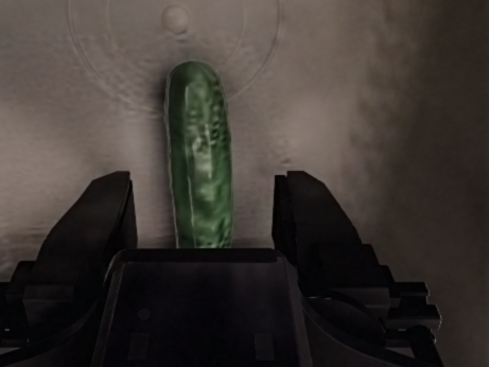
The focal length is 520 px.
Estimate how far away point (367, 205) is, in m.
0.172
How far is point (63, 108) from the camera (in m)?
0.158
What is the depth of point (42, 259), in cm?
11.2
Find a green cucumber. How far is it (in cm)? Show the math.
Position in the image: (192, 167)
Opposite edges: (168, 157), (231, 152)
Size in pixels = √((231 − 168)² + (157 − 152)²) = 63 px
Actual size ≈ 1.8 cm
Distance from the camera = focal length × actual size / size in pixels = 520 × 1.8 / 63 = 14.9 cm
